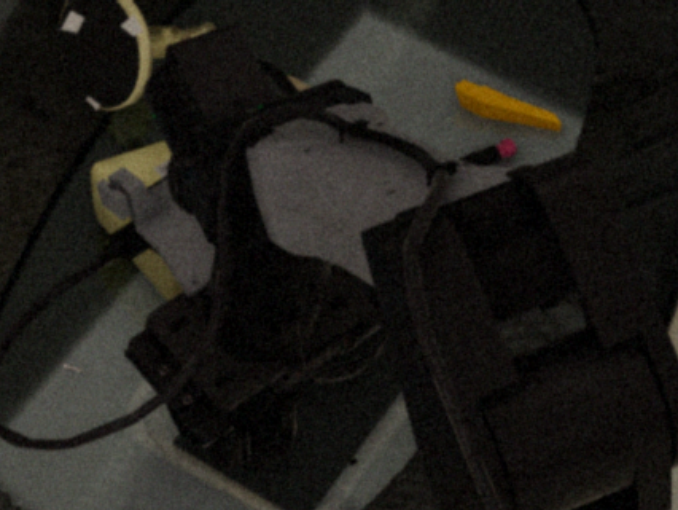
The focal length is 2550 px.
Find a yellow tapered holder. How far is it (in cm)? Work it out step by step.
Location: (487, 102)
Edge pixels: (455, 90), (556, 130)
Apparent size = √((556 − 455)² + (130 − 90)²) = 109 px
True size ≈ 6.6 cm
Depth = focal length × true size / apparent size = 2550 × 6.6 / 109 = 154.4 cm
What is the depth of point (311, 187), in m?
1.071
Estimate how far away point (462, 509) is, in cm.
95.9
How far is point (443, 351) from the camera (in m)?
0.931
